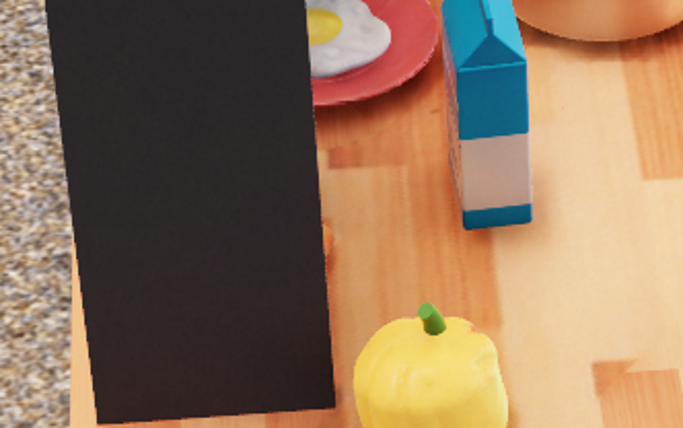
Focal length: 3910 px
From where the picture was taken, the yellow pepper seen at column 416, row 406 is about 1.32 m away.
The depth of the surface at column 396, row 254 is 1.44 m.
Between the surface at column 48, row 85 and the surface at column 153, row 31, the lens is nearest to the surface at column 153, row 31.
From the lens, the surface at column 77, row 175 is about 1.30 m away.
The distance between the lens and the surface at column 646, row 46 is 1.53 m.
A straight line from the yellow pepper seen at column 416, row 406 to the surface at column 153, row 31 would be 0.16 m long.
